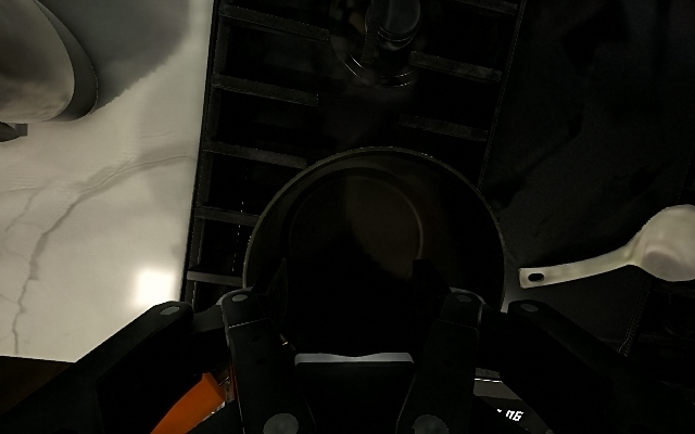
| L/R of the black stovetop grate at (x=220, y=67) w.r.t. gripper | left |
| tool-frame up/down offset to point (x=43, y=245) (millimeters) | down by 41 |
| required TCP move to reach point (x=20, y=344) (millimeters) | left by 330, then down by 140, then forward by 139 |
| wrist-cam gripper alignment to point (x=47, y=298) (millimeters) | left by 300, then down by 95 |
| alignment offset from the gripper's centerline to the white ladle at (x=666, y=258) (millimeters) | right by 347, then down by 68 |
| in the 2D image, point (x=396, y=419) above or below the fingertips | below |
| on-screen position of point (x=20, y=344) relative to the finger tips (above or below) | below |
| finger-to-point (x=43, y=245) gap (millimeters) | 336 |
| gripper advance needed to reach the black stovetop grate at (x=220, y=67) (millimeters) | 170 |
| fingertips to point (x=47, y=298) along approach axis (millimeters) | 147 |
